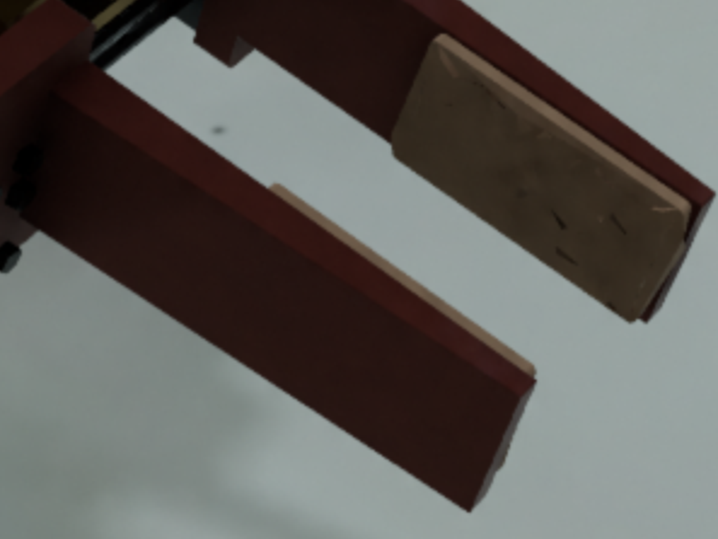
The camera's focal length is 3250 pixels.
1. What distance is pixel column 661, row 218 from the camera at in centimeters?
39.7 centimetres
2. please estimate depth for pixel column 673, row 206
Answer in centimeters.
39.5 centimetres
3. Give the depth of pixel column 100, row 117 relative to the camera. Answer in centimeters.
38.2 centimetres
